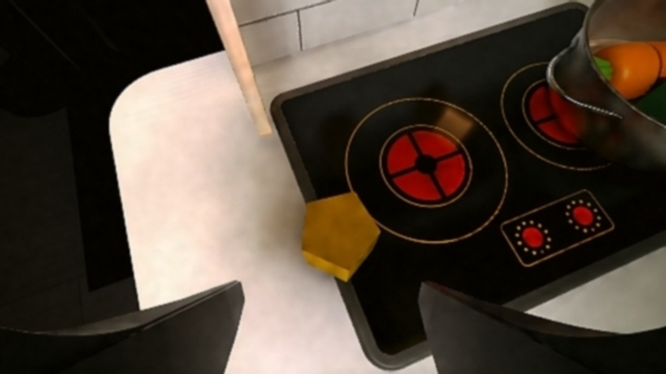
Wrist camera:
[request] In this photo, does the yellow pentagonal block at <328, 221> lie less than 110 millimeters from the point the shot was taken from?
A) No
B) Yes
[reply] A) No
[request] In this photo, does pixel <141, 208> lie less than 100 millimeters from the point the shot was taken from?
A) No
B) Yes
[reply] A) No
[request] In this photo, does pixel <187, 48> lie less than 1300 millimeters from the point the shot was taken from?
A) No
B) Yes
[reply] B) Yes
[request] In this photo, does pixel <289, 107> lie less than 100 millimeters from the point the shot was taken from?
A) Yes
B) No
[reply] B) No
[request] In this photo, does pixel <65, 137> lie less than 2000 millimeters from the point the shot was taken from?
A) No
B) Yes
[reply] B) Yes
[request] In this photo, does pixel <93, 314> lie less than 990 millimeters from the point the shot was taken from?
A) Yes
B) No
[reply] A) Yes
